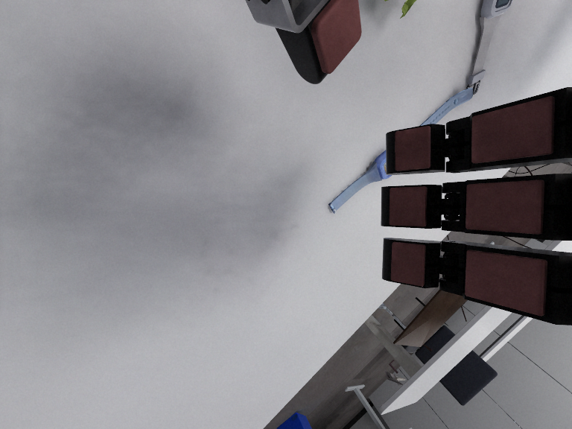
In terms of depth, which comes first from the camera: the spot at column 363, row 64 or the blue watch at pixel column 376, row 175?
The spot at column 363, row 64 is closer.
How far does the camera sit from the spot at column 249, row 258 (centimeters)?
Close to 28.9 centimeters.
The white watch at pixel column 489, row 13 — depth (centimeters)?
Close to 25.4 centimeters.
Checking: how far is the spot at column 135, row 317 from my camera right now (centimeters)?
The spot at column 135, row 317 sits about 25.7 centimeters away.
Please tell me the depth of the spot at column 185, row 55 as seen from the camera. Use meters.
The spot at column 185, row 55 sits about 0.165 meters away.
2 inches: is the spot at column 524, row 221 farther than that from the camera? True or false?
true
